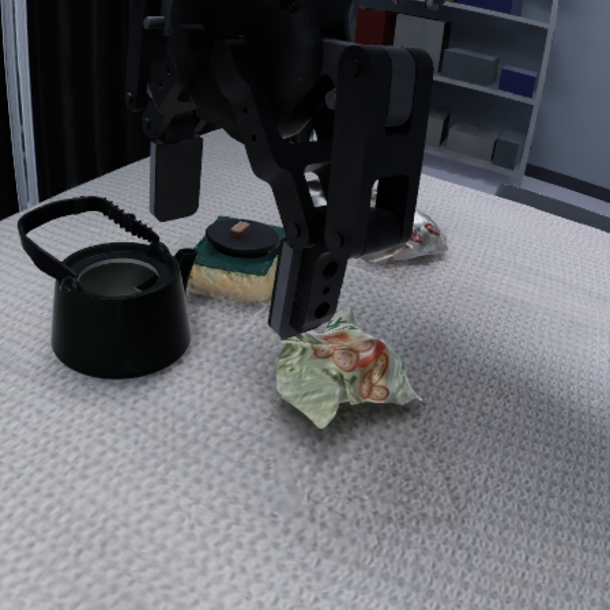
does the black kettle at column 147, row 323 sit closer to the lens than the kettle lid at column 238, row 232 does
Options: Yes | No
Yes
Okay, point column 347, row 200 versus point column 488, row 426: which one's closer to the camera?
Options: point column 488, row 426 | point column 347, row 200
point column 347, row 200
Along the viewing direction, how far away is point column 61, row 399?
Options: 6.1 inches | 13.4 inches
13.4 inches
